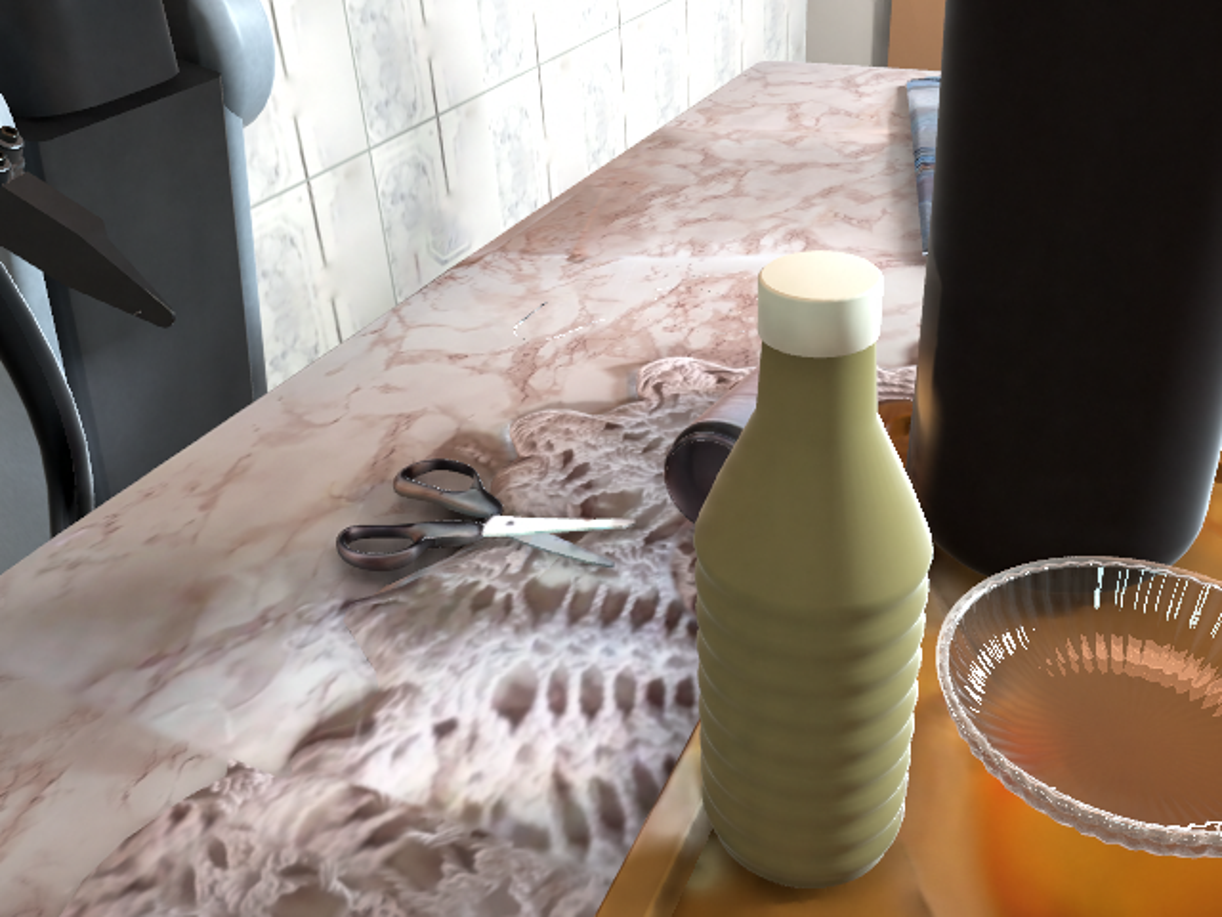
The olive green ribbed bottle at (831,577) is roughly 58 mm across.
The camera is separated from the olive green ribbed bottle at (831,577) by 274 mm.
